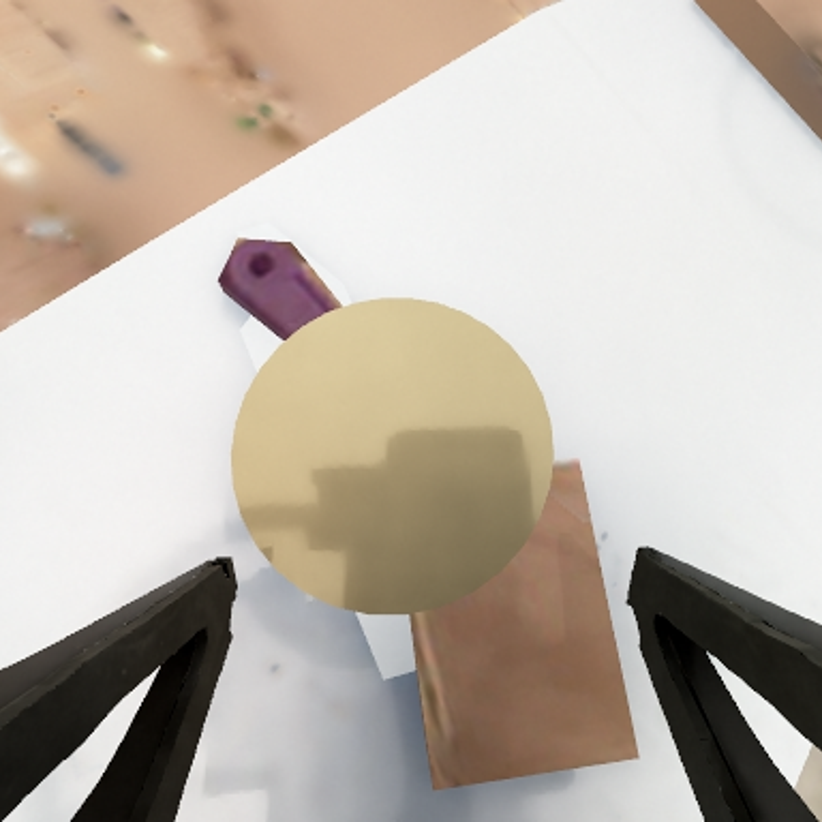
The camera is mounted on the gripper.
### What's the left-right separation from the fingertips to the beige disc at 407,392, in mm?
left 6mm

### Does the purple tapered bar lie on the left-hand or right-hand side of the gripper?
left

### In gripper coordinates, how is the surface at 773,46 offset from the fingertips, in mm?
right 242mm, up 193mm and forward 286mm

### In 3D, how far are the fingertips from the surface at 422,649, in mm?
approx. 57mm

### Do I correct left or right to get aligned with the surface at 249,339?
left

### What's the depth to the beige disc, in mm?
approx. 131mm

### How far into the scene is the purple tapered bar, counting from the camera, in mm?
approx. 163mm

